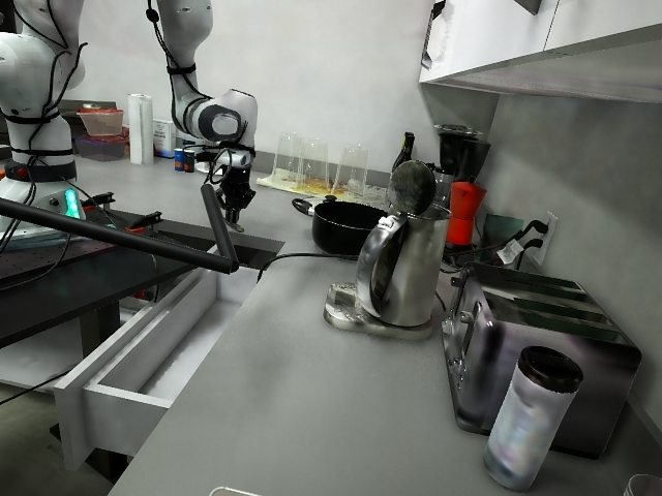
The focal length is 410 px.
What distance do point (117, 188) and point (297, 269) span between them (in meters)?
0.807

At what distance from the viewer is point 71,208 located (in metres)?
0.926

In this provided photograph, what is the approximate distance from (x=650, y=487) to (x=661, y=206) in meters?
0.391

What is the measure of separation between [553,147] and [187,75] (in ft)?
3.060

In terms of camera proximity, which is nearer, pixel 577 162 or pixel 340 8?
pixel 577 162

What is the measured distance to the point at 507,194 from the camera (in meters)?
1.352

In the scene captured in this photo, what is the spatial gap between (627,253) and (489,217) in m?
0.443

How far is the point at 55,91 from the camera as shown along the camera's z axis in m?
0.878

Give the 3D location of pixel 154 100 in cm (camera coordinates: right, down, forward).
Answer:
(-81.7, -68.3, 190.9)

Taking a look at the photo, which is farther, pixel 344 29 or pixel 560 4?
pixel 344 29

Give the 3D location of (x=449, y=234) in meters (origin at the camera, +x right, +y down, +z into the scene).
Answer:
(0.360, -0.042, 1.250)

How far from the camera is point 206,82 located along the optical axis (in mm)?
1843

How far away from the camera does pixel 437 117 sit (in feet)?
5.757

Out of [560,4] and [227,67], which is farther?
[227,67]

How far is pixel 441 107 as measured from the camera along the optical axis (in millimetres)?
1739

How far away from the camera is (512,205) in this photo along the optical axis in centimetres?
128.2

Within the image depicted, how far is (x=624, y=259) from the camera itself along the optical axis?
26.78 inches

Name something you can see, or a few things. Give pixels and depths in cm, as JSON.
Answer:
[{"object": "black tapered container", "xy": [467, 158], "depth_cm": 157.9}, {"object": "paper towel roll", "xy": [140, 131], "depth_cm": 170.6}, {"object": "steel kettle", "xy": [415, 266], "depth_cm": 77.5}, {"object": "pale travel mug", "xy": [527, 427], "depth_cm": 50.1}]
